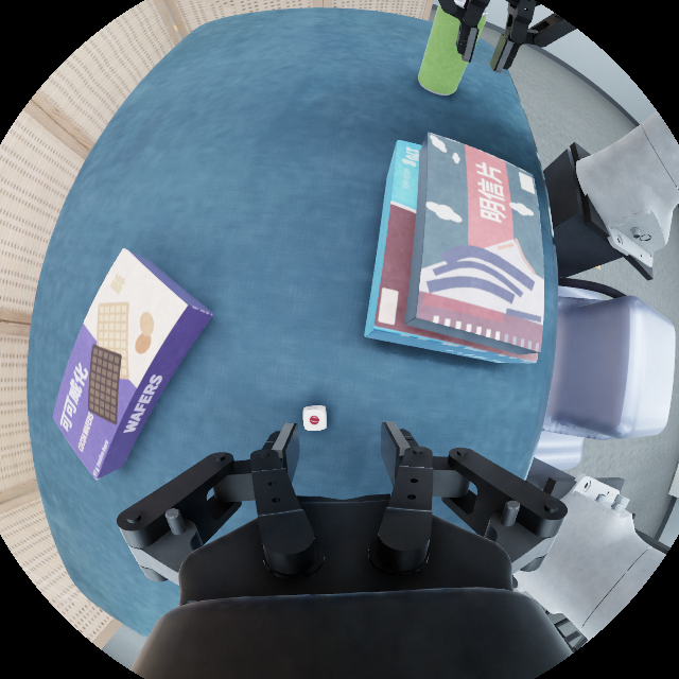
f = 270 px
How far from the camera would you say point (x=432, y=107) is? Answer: Approximately 0.240 metres
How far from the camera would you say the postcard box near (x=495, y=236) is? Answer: Approximately 0.146 metres
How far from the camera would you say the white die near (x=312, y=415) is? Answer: Approximately 0.202 metres
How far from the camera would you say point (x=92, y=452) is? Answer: Approximately 0.167 metres
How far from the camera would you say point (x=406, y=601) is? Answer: Approximately 0.019 metres
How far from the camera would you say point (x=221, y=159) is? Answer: Approximately 0.233 metres
